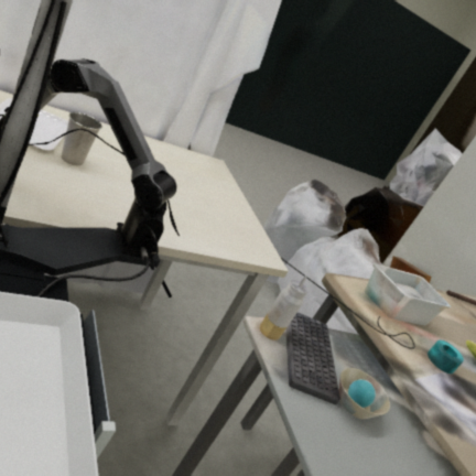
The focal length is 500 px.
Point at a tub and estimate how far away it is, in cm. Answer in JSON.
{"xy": [382, 285], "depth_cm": 157.7}
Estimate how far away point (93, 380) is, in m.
0.84
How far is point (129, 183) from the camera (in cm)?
144.5
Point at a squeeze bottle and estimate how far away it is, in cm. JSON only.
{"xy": [289, 303], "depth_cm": 123.3}
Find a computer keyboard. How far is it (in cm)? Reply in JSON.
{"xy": [316, 358], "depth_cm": 127.0}
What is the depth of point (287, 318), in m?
1.25
